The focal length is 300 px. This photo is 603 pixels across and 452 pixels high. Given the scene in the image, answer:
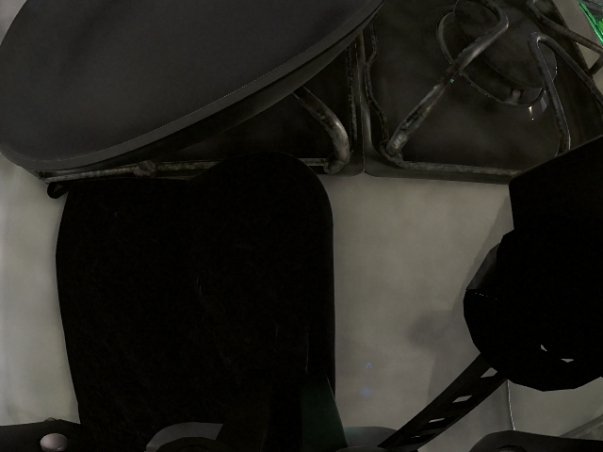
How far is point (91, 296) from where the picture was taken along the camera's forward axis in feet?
0.414

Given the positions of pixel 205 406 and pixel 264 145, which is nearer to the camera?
pixel 205 406

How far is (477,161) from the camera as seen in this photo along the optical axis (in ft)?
0.531

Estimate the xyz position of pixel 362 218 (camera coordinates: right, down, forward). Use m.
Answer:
(0.029, -0.003, 0.140)

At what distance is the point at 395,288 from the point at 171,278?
4.12 inches

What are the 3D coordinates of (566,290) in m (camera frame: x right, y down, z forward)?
(0.020, 0.005, 0.016)

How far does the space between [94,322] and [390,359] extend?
0.152 m

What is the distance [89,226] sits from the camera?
0.135m

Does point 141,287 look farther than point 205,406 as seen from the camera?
Yes

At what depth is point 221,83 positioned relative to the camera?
112 mm

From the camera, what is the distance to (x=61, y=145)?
95 mm

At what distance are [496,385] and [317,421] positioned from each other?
31mm

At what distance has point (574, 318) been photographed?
1.5 centimetres

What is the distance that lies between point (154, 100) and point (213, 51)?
0.113 feet

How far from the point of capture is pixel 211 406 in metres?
0.103

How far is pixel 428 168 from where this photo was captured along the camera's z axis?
5.51 inches

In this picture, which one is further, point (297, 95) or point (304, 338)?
point (297, 95)
